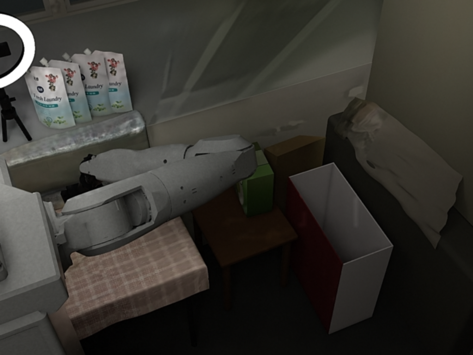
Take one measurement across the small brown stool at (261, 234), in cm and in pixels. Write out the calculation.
Actual size ≈ 30.9 cm
Endpoints: (215, 256), (289, 222)
Size in pixels = √((289 - 215)² + (256 - 222)²) = 81 px
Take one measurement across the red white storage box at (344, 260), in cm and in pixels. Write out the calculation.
Actual size ≈ 60.0 cm
Endpoints: (297, 174), (372, 312)
Size in pixels = √((372 - 297)² + (312 - 174)²) = 157 px
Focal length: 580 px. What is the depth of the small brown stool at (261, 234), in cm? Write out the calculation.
Distance = focal length · actual size / size in pixels = 580 · 30.9 / 81 = 221.3 cm
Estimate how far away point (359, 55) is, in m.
2.192
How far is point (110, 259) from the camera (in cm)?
177.8
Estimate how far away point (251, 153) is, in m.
1.404
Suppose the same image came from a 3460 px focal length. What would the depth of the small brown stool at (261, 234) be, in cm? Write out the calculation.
Distance = focal length · actual size / size in pixels = 3460 · 30.9 / 81 = 1319.9 cm
